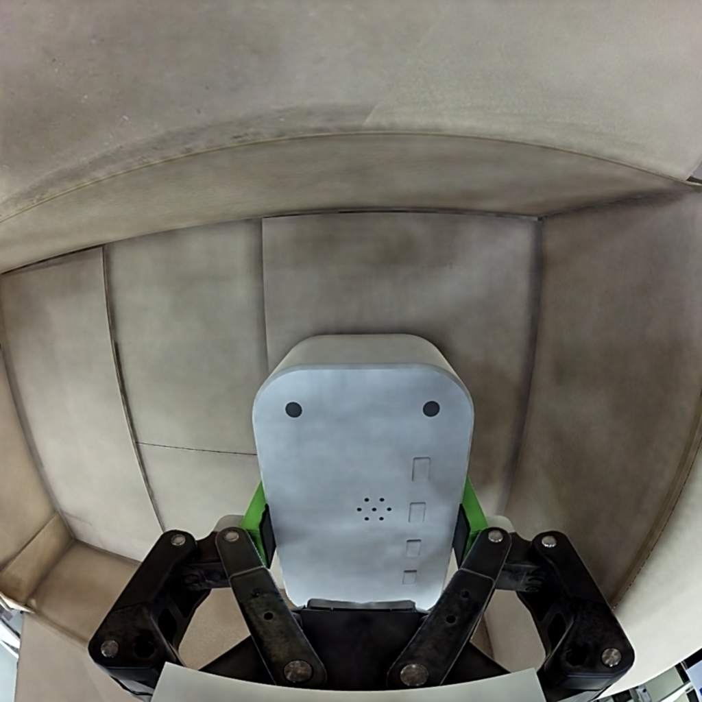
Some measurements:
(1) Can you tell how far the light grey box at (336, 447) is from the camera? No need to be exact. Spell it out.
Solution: eleven centimetres
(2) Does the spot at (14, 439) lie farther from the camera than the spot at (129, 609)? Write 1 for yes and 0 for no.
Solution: 1
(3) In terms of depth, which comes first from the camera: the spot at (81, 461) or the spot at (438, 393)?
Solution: the spot at (438, 393)
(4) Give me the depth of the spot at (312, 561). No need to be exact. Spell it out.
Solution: thirteen centimetres
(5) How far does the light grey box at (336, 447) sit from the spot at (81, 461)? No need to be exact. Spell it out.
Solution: twenty-one centimetres
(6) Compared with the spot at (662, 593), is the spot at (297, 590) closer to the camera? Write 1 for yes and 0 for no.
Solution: 0
